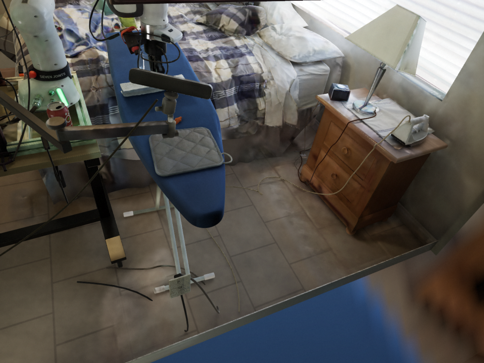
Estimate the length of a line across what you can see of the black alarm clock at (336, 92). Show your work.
Actual size ≈ 12.5 cm
Opposite edges: (328, 91), (350, 94)
Apparent size = √((350 − 328)² + (94 − 91)²) = 22 px
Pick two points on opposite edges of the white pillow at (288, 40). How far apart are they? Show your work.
Actual size ≈ 50.6 cm
Opposite edges: (262, 29), (331, 58)
Apparent size = √((331 − 262)² + (58 − 29)²) = 75 px
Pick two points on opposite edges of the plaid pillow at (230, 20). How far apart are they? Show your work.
Actual size ≈ 51.0 cm
Opposite edges: (197, 19), (265, 22)
Apparent size = √((265 − 197)² + (22 − 19)²) = 68 px
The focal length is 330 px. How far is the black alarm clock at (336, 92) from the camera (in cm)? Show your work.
Depth = focal length × actual size ÷ apparent size = 330 × 12.5 ÷ 22 = 187.5 cm
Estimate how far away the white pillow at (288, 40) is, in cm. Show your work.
Depth = focal length × actual size ÷ apparent size = 330 × 50.6 ÷ 75 = 222.6 cm
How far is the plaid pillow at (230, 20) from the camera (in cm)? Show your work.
Depth = focal length × actual size ÷ apparent size = 330 × 51.0 ÷ 68 = 247.5 cm
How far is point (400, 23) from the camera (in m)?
1.510
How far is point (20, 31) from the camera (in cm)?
104.5
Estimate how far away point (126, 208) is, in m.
2.034
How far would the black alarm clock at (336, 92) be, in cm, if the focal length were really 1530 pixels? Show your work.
Depth = focal length × actual size ÷ apparent size = 1530 × 12.5 ÷ 22 = 869.3 cm
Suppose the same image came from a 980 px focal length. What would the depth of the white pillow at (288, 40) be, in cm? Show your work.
Depth = focal length × actual size ÷ apparent size = 980 × 50.6 ÷ 75 = 661.2 cm
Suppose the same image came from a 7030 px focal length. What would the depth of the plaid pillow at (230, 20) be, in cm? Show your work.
Depth = focal length × actual size ÷ apparent size = 7030 × 51.0 ÷ 68 = 5272.5 cm
